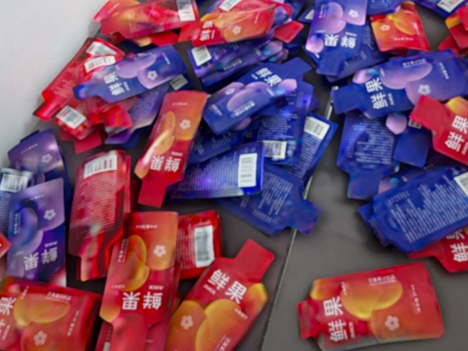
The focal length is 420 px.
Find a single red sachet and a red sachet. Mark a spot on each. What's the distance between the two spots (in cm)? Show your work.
Single red sachet: at (367, 299), depth ≈ 38.9 cm
Red sachet: at (214, 339), depth ≈ 39.1 cm
Difference across the image ≈ 14.6 cm
Depth difference = 39.1 - 38.9 = 0.2 cm
Total distance = √(difference across the image² + depth difference²) = √(14.6² + 0.2²) = 14.6 cm
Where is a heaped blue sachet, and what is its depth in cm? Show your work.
Location: (397, 89)
Edges: (333, 102), (462, 69)
Span in pixels = √((462 - 333)² + (102 - 69)²) = 133 px
Real span ≈ 14.2 cm
Distance = focal length × real span / span in pixels = 420 × 14.2 / 133 = 44.8 cm
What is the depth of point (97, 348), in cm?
39.4
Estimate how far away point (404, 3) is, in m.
0.573
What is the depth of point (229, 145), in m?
0.475
